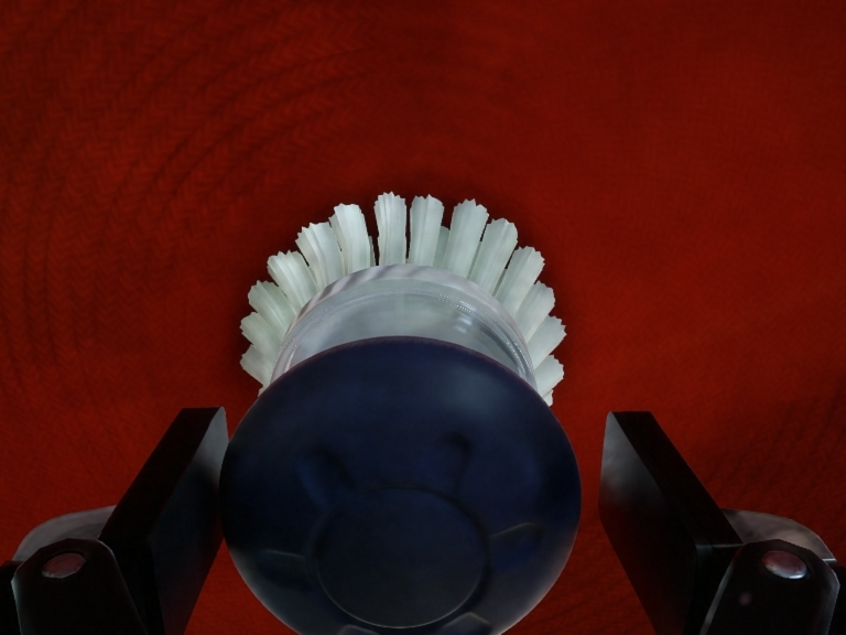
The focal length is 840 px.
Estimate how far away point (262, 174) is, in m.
0.18
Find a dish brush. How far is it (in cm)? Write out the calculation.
Pixel: (441, 507)
Endpoints: (245, 413), (554, 413)
Size in the image = 554 - 245 = 309 px
Physical size ≈ 4.7 cm
Depth = focal length × physical size / size in the image = 840 × 4.7 / 309 = 12.8 cm
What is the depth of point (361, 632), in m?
0.13
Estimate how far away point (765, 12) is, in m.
0.17
